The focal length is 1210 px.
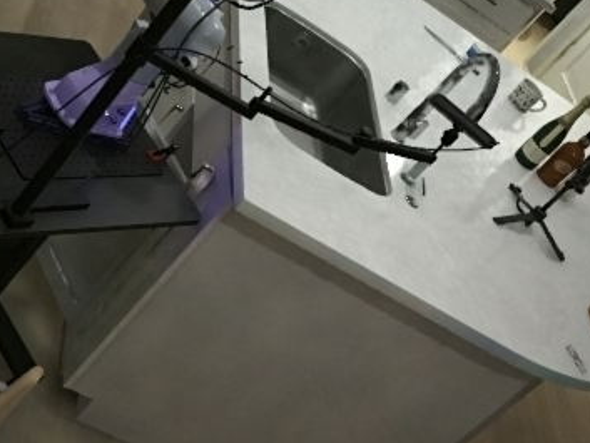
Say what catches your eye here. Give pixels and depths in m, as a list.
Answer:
- amber liquor bottle [565,168]: 4.010 m
- chrome faucet [447,84]: 3.409 m
- green champagne bottle [525,152]: 4.017 m
- patterned white mug [525,96]: 4.370 m

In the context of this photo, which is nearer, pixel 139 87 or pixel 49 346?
pixel 139 87

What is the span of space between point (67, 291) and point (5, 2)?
157.9cm

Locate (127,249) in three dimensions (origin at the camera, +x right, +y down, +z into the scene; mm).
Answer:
(-447, 76, 3234)

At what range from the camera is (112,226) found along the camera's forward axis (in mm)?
2675

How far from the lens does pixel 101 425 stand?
3.307 m

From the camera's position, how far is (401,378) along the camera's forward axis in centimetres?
324.9

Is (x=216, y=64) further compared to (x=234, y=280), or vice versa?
(x=216, y=64)

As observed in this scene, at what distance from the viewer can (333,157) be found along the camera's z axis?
363.2 cm

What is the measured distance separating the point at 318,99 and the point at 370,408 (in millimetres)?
1052

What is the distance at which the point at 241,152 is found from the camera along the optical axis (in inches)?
113.40

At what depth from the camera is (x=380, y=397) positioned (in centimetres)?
329.0

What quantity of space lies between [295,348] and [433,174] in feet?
2.335

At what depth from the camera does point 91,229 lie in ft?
8.621

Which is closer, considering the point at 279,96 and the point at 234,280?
the point at 234,280

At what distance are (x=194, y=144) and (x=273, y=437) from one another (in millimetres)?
842

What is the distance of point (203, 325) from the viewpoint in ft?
10.150

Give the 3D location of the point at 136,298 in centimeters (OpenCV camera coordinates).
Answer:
(-40.0, 19.4, 304.8)
